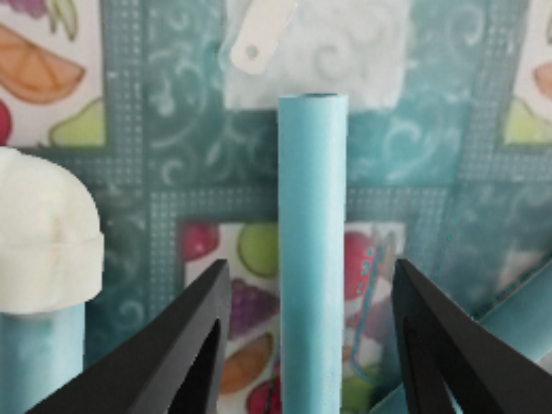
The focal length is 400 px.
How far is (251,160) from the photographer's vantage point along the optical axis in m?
0.137

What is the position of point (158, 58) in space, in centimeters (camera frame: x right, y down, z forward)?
(-3.4, -4.8, 13.0)

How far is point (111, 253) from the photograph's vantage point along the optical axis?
0.153 metres

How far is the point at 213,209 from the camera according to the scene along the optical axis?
0.473 feet

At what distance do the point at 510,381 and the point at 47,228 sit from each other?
0.117 m

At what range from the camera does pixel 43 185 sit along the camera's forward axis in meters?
0.123

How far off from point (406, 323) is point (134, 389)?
0.064 metres

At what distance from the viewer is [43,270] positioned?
12.2 cm

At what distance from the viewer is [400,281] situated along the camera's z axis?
101 millimetres

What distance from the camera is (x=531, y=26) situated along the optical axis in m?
0.115

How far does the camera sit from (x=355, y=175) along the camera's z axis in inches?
5.34

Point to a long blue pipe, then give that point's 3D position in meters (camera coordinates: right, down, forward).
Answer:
[323, 190], at (0.016, -0.006, 0.117)

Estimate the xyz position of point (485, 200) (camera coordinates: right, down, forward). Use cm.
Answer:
(7.6, -0.3, 13.4)
